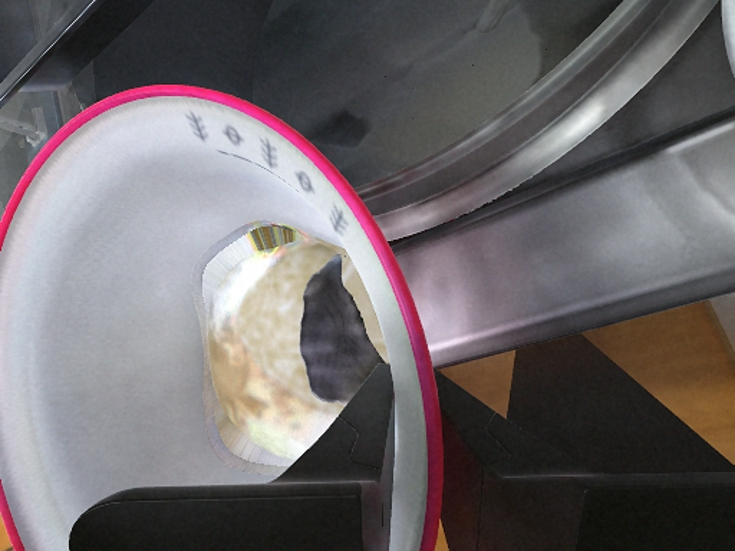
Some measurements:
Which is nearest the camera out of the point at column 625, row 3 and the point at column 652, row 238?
The point at column 625, row 3.
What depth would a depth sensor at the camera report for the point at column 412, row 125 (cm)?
45.7 cm.
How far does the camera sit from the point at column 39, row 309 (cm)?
15.2 cm.
